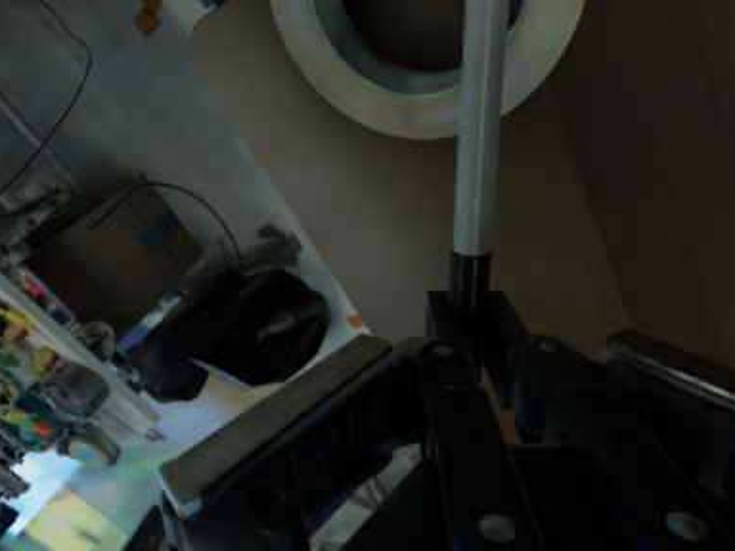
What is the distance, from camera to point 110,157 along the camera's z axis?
153.3cm

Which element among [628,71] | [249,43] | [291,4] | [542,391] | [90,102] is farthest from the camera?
[90,102]

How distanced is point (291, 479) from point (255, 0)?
210 mm

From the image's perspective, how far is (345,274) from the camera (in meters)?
0.313

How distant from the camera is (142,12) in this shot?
3.921ft

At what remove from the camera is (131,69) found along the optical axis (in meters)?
1.308

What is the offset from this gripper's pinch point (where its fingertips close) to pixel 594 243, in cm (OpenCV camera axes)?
(7.4, -2.8, 7.1)

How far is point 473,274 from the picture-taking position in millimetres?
149

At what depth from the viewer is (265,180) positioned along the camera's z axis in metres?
1.386

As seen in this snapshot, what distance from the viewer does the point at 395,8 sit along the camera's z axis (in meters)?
0.207

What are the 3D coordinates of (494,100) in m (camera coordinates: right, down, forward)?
(0.032, -0.045, 0.132)

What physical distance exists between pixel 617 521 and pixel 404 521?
32mm

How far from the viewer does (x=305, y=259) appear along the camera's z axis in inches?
59.84

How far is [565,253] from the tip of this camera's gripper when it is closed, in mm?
105

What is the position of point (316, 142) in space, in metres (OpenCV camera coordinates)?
(-0.026, -0.067, 0.260)

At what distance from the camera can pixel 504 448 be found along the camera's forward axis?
8.6cm

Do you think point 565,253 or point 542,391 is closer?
point 542,391

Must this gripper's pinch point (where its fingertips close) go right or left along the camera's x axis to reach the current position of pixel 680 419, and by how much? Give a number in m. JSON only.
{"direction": "right", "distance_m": 0.039}

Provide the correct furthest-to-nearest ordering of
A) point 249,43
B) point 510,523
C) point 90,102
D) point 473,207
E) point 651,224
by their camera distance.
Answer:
1. point 90,102
2. point 651,224
3. point 249,43
4. point 473,207
5. point 510,523

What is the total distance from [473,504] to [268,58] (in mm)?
221

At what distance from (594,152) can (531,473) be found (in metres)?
0.306

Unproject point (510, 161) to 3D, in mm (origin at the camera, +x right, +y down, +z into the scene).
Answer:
(64, -51, 231)

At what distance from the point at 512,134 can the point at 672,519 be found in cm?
18.0

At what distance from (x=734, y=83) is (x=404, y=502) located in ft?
1.070

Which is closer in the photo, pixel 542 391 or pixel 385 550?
pixel 385 550

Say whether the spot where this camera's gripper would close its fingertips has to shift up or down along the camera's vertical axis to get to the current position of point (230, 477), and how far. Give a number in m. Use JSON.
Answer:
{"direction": "down", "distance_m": 0.020}
